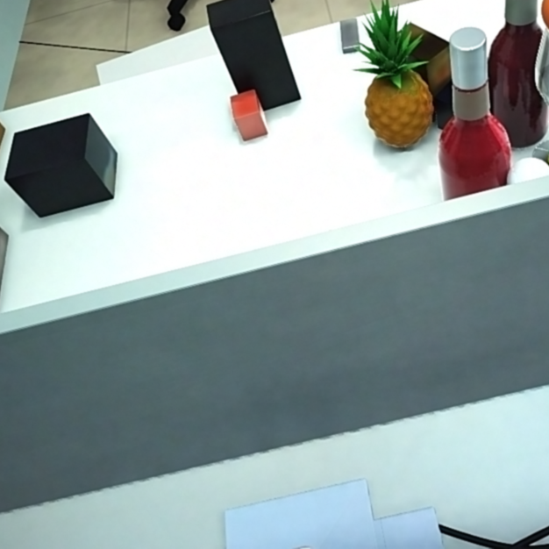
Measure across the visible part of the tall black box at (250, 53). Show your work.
Real size ≈ 9.2 cm
Edges: (223, 62), (284, 42)
Apparent size = sqrt((284 - 223)^2 + (62 - 42)^2) = 64 px
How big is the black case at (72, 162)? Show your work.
Real size ≈ 16.7 cm
Edges: (5, 180), (116, 151)
Apparent size = sqrt((116 - 5)^2 + (180 - 151)^2) = 115 px
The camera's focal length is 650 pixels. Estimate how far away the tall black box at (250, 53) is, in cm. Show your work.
Depth = focal length * real size / apparent size = 650 * 9.2 / 64 = 93.4 cm
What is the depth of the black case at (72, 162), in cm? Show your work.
Depth = focal length * real size / apparent size = 650 * 16.7 / 115 = 94.4 cm
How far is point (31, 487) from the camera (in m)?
0.656
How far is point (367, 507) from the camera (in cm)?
64.0
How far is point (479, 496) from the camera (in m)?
0.632
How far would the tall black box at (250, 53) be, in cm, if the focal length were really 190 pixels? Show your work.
Depth = focal length * real size / apparent size = 190 * 9.2 / 64 = 27.3 cm
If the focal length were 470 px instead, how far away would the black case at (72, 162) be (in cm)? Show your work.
Depth = focal length * real size / apparent size = 470 * 16.7 / 115 = 68.3 cm
